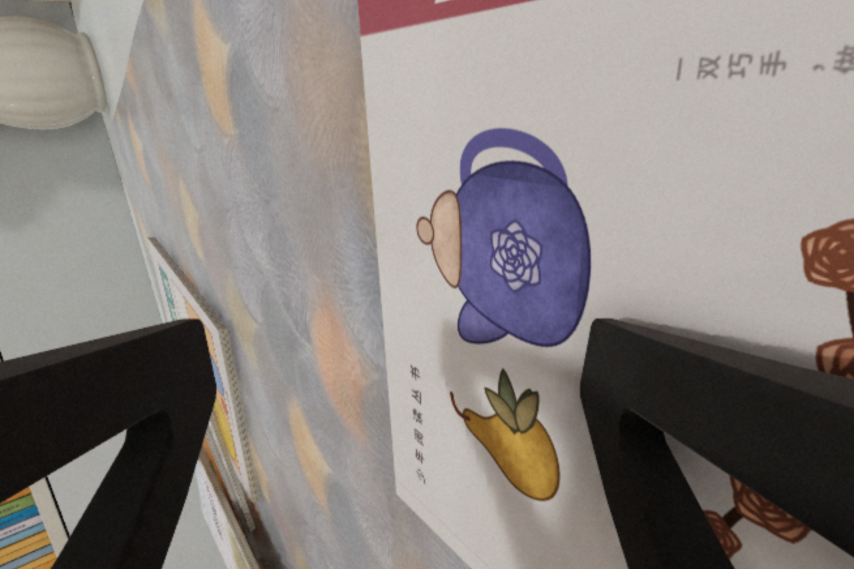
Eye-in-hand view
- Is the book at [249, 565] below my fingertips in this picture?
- Yes.
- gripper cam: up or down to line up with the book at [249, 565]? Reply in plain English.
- Looks like down.
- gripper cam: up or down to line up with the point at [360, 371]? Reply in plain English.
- Looks like down.
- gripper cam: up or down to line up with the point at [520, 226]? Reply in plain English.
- Looks like up.
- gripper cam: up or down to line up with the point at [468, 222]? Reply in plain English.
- Looks like up.
